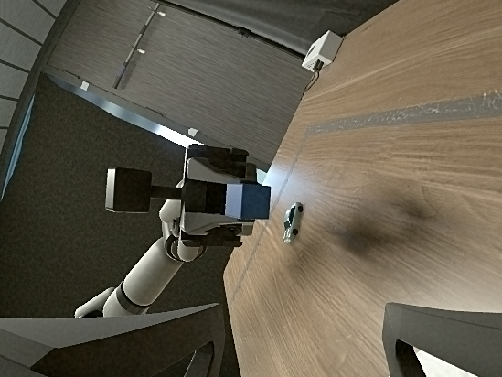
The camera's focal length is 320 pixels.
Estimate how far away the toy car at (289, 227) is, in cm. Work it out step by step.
Actual size ≈ 7.1 cm
Edge pixels: (286, 243), (296, 202)
Apparent size = √((296 - 286)² + (243 - 202)²) = 42 px
Distance = focal length × actual size / apparent size = 320 × 7.1 / 42 = 54.1 cm
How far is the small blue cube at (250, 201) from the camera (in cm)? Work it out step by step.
Actual size ≈ 3.4 cm
Edge pixels: (226, 200), (269, 203)
Apparent size = √((269 - 226)² + (203 - 200)²) = 43 px
Distance = focal length × actual size / apparent size = 320 × 3.4 / 43 = 25.3 cm
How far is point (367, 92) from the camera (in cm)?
49.6
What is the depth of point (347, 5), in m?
0.633
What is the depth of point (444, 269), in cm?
22.2
